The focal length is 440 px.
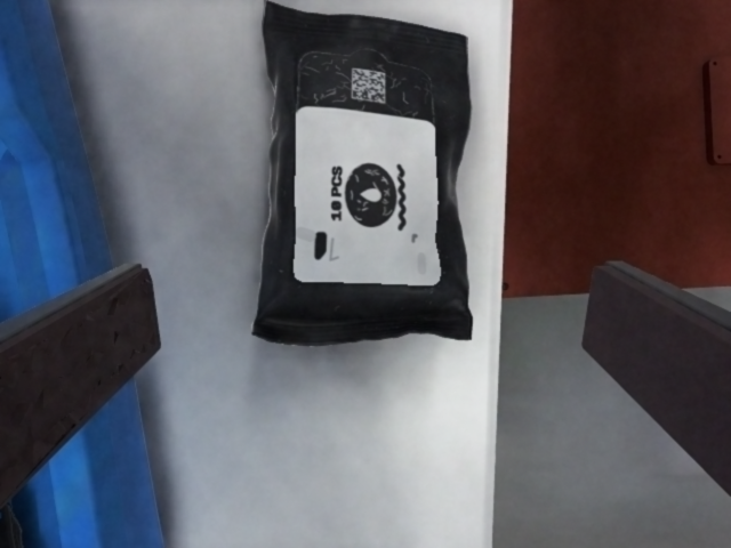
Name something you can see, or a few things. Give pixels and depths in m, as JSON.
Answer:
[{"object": "black packet", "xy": [359, 281], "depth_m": 0.160}]

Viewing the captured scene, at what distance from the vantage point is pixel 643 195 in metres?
0.710

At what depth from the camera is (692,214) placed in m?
0.711

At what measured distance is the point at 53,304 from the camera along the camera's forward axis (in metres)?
0.072

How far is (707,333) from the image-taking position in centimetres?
6.1

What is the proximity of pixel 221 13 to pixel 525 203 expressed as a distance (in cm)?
60.6

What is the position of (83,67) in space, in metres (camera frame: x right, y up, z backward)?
(-0.126, 0.092, -0.196)

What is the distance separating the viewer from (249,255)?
197 millimetres

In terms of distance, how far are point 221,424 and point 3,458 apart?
14.8 centimetres

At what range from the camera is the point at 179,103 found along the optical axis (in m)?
0.197

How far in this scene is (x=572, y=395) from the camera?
970mm

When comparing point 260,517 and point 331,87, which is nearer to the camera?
point 331,87

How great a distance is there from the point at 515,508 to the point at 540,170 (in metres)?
0.736

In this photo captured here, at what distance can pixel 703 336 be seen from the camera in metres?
0.062

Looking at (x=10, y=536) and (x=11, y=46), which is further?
(x=10, y=536)

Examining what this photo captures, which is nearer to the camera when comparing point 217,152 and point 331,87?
point 331,87

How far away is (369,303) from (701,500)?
1207 mm

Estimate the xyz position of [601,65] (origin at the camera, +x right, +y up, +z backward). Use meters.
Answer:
(0.382, 0.337, -0.708)
